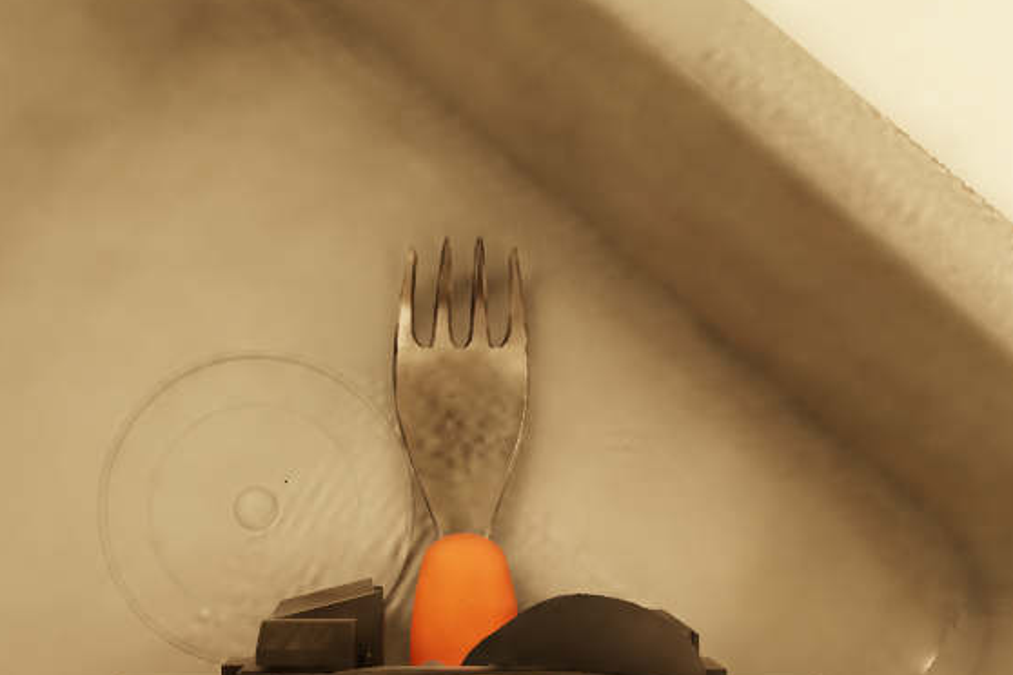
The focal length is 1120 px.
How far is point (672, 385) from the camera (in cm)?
20.4
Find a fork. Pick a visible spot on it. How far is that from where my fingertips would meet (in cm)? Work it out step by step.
Where the fingertips would meet: pixel (462, 664), depth ≈ 19.7 cm
Fork: pixel (472, 420), depth ≈ 20.1 cm
Forward = object depth - fingertip depth = 20.1 - 19.7 = 0.4 cm
Right of the fingertips ≈ 0.2 cm
Down from the fingertips ≈ -4.3 cm
Distance = √(forward² + right² + down²) = √(0.4² + 0.2² + (-4.3)²) = 4.3 cm
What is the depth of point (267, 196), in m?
0.206
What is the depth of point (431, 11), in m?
0.171
